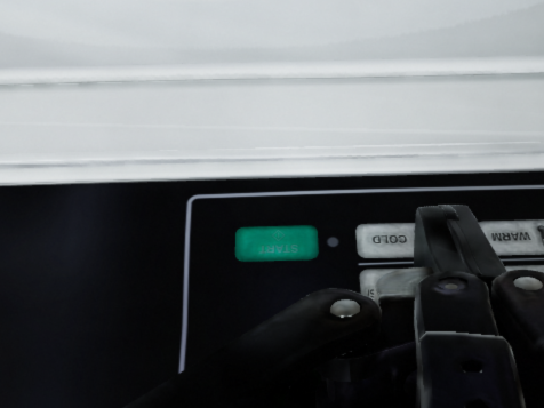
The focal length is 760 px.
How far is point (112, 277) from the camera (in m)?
0.210
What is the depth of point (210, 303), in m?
0.205
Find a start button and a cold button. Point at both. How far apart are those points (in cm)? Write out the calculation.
Start button: pixel (301, 239), depth ≈ 21.5 cm
Cold button: pixel (386, 234), depth ≈ 21.5 cm
Gap in the image plane ≈ 2.4 cm
Depth gap = 21.5 − 21.5 = 0.0 cm
Total distance = √(gap in the image plane² + depth gap²) = √(2.4² + 0.0²) = 2.4 cm
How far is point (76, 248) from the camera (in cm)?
21.5
